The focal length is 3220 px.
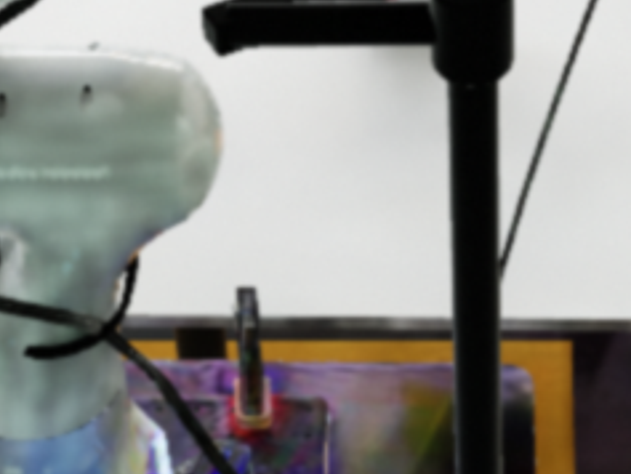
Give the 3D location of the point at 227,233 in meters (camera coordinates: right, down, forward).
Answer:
(-0.065, -0.003, 2.395)

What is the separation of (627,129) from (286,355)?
0.92 metres

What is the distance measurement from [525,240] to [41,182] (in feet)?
2.21

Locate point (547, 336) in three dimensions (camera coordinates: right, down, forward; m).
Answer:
(0.238, 0.103, 3.321)

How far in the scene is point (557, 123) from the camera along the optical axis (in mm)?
2466

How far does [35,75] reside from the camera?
178.0 cm

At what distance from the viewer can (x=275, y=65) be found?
253.2cm

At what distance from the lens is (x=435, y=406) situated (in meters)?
2.18

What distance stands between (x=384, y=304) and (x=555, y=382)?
0.96 meters

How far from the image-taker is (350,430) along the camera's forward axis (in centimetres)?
217.2

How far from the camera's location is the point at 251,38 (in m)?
1.54

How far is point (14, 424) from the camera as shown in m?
1.91

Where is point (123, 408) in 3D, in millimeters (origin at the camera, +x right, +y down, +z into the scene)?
(-117, 105, 1957)

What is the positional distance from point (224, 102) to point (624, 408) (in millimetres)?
877

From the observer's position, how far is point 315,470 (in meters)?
2.13

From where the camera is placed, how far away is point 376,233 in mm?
2388
